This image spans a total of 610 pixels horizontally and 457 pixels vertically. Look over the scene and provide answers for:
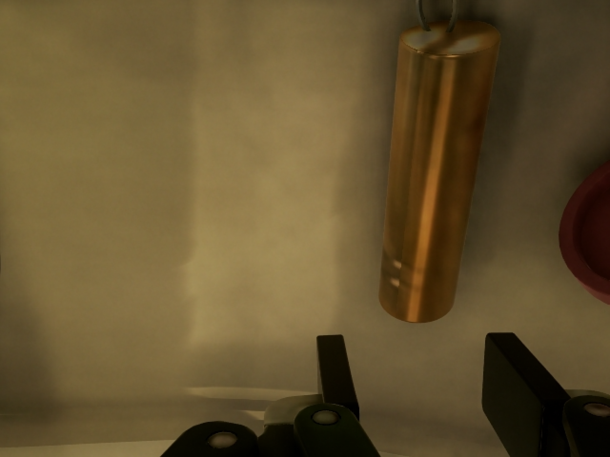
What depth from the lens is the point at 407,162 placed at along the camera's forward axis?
0.167m

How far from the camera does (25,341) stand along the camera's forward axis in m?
0.242

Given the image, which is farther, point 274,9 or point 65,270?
point 65,270

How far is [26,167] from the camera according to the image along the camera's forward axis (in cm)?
19.4

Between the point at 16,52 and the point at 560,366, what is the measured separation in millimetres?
204

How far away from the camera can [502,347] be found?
156 mm

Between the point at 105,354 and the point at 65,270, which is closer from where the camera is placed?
the point at 65,270

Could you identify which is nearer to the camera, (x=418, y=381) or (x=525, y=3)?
(x=525, y=3)

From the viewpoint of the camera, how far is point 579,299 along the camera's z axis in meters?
0.222

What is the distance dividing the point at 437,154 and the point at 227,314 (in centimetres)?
10.2

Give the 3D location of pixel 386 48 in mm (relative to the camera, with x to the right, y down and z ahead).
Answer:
(20, -45, 167)

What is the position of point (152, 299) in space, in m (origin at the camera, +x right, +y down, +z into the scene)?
(-0.052, 0.024, 0.227)

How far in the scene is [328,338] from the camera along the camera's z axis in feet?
0.531

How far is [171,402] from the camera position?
0.854ft

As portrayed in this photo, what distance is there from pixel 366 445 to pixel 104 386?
171 mm

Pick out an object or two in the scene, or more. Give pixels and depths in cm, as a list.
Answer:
- small torch (456, 109): 15.4 cm

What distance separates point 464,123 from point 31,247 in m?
0.139

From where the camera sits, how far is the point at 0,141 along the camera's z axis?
18.8cm
